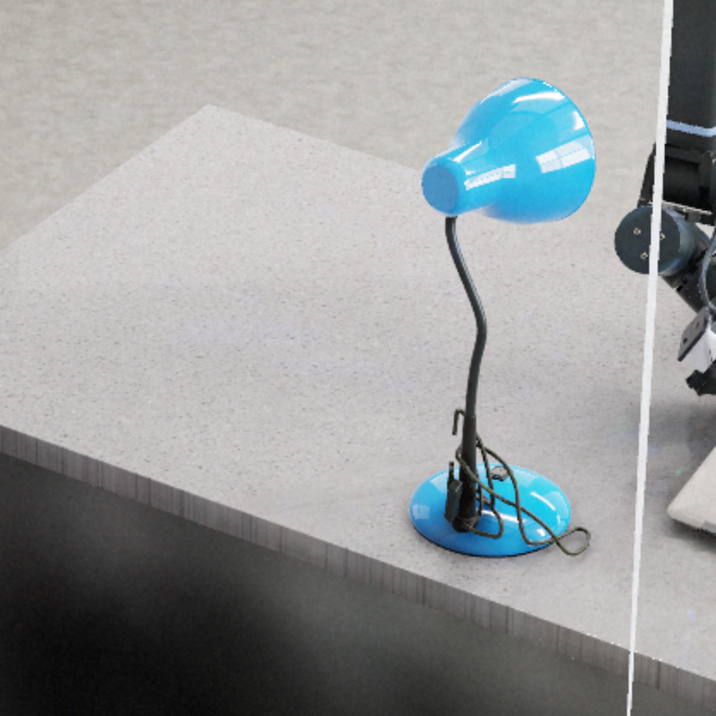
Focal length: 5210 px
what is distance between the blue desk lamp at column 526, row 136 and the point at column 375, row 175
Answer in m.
0.7 metres
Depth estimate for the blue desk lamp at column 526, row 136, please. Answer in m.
4.5 metres
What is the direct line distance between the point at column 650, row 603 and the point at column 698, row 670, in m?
0.1 metres
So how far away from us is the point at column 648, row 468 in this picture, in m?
4.7 metres
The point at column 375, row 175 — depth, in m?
5.2 metres
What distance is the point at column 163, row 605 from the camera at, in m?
4.8 metres
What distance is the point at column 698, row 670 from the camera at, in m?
4.4 metres
